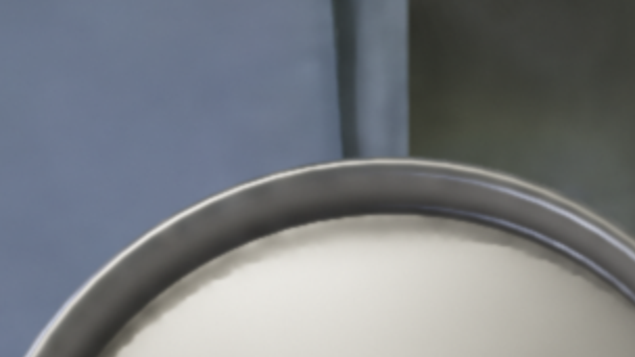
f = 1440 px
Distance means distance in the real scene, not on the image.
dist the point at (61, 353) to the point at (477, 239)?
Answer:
31 millimetres.
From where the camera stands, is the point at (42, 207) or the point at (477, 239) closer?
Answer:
The point at (477, 239).
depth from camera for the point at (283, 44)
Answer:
187 millimetres.
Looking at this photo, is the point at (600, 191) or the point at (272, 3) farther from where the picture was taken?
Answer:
The point at (600, 191).
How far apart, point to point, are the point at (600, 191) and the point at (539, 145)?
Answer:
23 millimetres.
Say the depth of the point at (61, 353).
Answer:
100 millimetres.
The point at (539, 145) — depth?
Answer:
419 millimetres.
